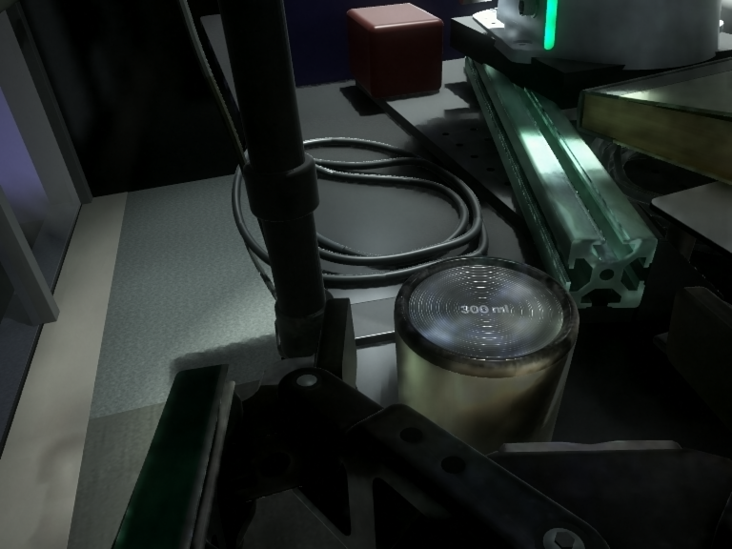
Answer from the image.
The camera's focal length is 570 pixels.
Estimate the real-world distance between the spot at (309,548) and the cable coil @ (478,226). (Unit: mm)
It comes to 1069mm.
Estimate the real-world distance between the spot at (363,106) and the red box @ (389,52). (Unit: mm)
It comes to 62mm.
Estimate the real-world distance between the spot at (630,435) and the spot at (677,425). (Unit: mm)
It comes to 21mm.
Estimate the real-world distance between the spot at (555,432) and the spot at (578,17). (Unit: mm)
It comes to 310mm.
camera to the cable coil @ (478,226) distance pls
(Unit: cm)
That's 35cm.
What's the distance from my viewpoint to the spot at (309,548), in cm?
Maybe 121cm.
